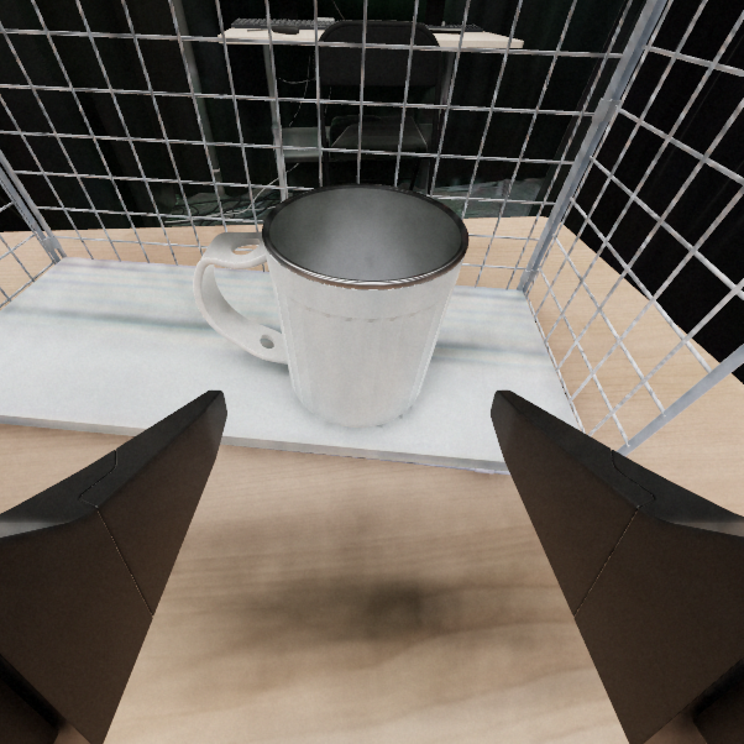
Input: How far do the fingertips need to slide left or right to match up with the white mug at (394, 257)?
1: right by 2.2 cm 2: left by 2.2 cm
Output: 1
Input: How far forward is the wire rack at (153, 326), measured from the fingertips along where the gripper points?
1: 13.2 cm 2: 28.2 cm
Output: 1
Input: What distance is the surface at (565, 247) from the robot's fingertips?
1: 63.1 cm 2: 20.6 cm 3: 36.0 cm 4: 11.7 cm
Output: 3
Input: How far away along the pointing direction is the white mug from the gripper fingertips?
1: 6.4 cm 2: 10.4 cm 3: 27.2 cm 4: 16.8 cm
Output: 2
Input: Looking at the wrist feed, should the fingers be moved up or down to point at the white mug?
1: down 2: up
Output: 2
Input: how far ahead of the gripper tips is the surface at (362, 449) along its axis
1: 9.1 cm 2: 18.0 cm 3: 2.4 cm 4: 4.6 cm
Output: 4
Input: Would moving the gripper 8 cm in its pointing direction leave it still before the surface at (305, 457)?
1: No 2: Yes
Output: 1
